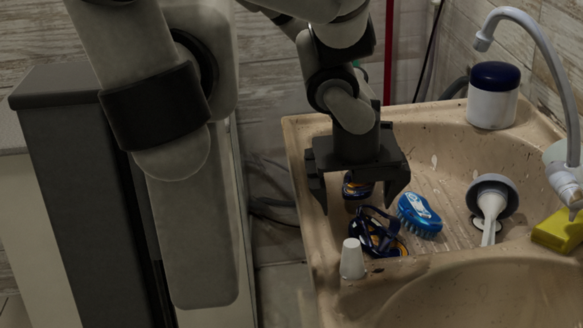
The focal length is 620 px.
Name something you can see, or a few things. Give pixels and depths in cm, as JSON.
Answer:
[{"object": "navy sandal", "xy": [380, 238], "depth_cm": 102.9}, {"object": "grey tap spout", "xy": [567, 93], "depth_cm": 79.3}, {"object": "small cylinder", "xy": [350, 270], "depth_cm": 86.8}, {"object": "white jar", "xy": [489, 113], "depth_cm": 121.6}, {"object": "black cable", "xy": [420, 80], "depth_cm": 177.1}]

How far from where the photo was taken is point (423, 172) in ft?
4.280

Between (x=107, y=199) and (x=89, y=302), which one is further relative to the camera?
(x=89, y=302)

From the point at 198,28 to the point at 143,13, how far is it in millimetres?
80

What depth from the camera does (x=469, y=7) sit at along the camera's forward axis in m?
1.584

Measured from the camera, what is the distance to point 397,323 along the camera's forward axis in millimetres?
847

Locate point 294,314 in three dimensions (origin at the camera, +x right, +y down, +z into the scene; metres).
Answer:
(0.011, 0.516, 2.129)

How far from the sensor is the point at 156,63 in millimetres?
573

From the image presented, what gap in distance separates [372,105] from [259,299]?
1.263 m

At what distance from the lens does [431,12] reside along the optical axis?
1.906 metres

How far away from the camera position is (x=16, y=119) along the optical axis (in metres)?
1.544

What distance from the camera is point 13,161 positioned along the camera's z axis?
1449 mm

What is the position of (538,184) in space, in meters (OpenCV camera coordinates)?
(0.460, 0.039, 1.158)

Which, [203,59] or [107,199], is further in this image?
[107,199]

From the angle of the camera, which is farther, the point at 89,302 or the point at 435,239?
the point at 435,239

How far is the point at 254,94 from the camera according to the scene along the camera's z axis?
2.025m

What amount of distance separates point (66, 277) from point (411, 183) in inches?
37.22

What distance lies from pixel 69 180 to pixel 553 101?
0.903 metres
